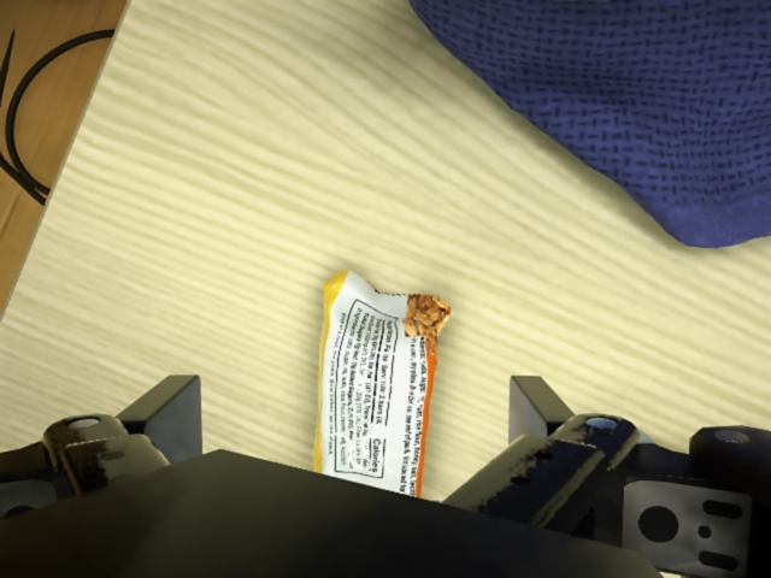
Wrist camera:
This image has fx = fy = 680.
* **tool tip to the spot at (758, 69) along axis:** 8.4 centimeters
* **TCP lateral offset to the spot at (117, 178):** left: 9.6 centimeters
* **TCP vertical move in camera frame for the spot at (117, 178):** up
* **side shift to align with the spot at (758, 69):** right: 13.7 centimeters
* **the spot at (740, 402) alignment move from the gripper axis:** right: 14.5 centimeters, down: 2.7 centimeters
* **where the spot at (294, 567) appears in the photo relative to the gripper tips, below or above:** below
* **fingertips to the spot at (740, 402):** 17.7 centimeters
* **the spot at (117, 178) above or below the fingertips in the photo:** above
